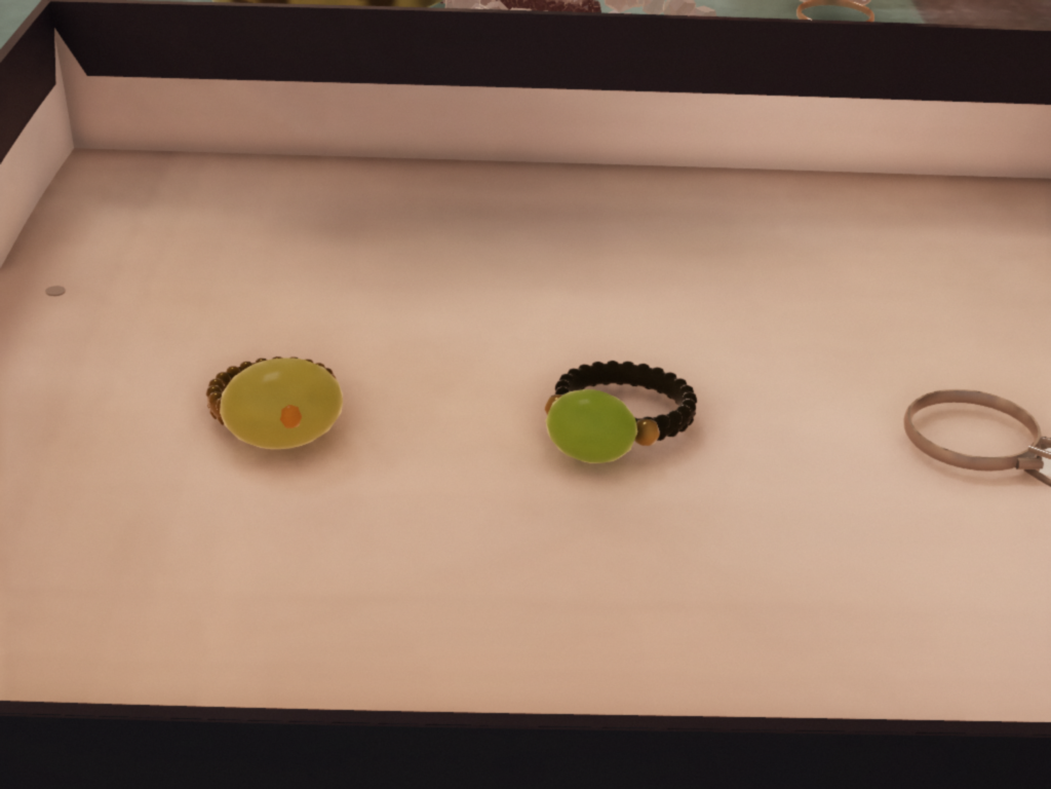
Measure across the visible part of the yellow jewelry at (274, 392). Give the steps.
Actual size ≈ 1.3 cm
Opposite edges: (274, 357), (274, 448)
Apparent size = 448 − 357 = 91 px
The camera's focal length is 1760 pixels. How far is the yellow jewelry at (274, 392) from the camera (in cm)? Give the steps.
Distance = focal length × actual size / apparent size = 1760 × 1.3 / 91 = 25.1 cm
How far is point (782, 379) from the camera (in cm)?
26.7
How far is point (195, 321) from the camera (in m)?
0.28
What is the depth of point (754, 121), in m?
0.33
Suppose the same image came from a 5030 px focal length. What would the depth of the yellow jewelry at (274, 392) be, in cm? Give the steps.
Distance = focal length × actual size / apparent size = 5030 × 1.3 / 91 = 71.9 cm
